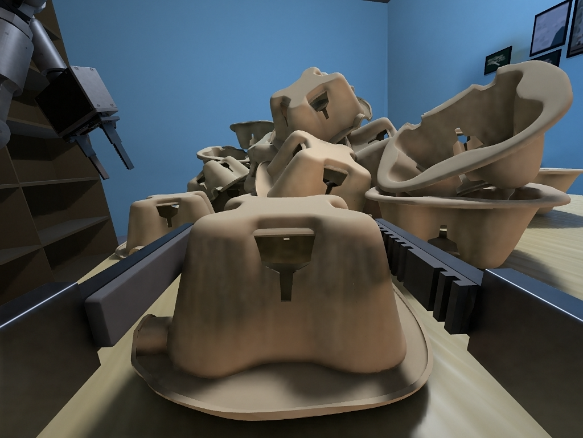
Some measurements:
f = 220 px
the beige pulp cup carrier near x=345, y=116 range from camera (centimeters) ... 22.6
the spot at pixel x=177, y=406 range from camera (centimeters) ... 7.2
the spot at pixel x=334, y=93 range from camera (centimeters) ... 21.3
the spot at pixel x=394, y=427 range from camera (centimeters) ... 6.2
